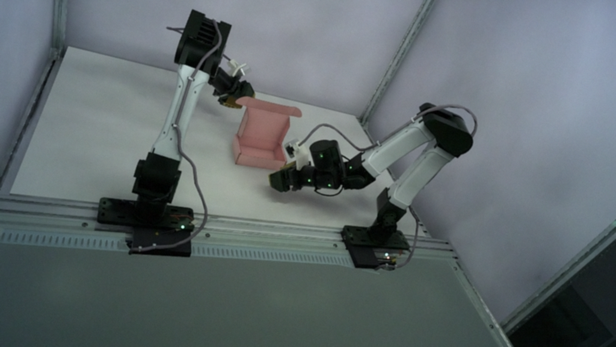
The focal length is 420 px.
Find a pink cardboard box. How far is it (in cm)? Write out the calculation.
Position in the image: (264, 120)
Endpoints: (260, 168), (269, 102)
Apparent size = √((269 − 260)² + (168 − 102)²) = 67 px
True size ≈ 19.6 cm
Distance from the camera = focal length × true size / apparent size = 420 × 19.6 / 67 = 122.9 cm
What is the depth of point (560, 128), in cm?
107.9
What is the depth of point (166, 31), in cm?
145.6
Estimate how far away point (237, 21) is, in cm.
149.6
